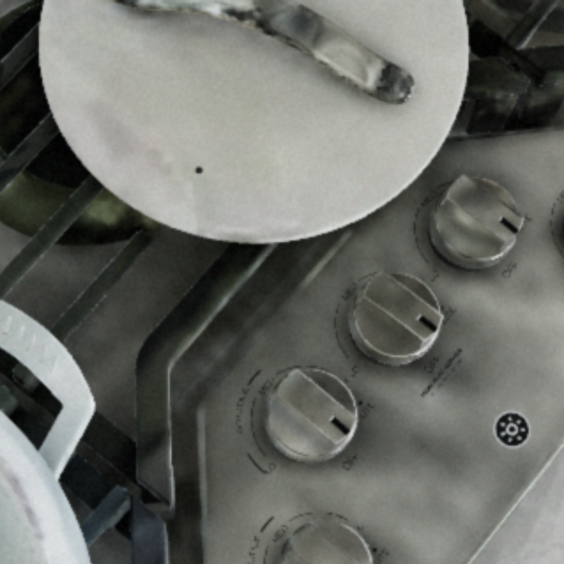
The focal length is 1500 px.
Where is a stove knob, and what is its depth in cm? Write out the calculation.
Position in the image: (294, 407)
Opposite edges: (310, 367), (310, 462)
Span in pixels = 462 − 367 = 95 px
True span ≈ 4.4 cm
Depth = focal length × true span / span in pixels = 1500 × 4.4 / 95 = 69.5 cm
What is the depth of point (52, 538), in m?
0.527
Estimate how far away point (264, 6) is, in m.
0.678
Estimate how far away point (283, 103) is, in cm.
69.8
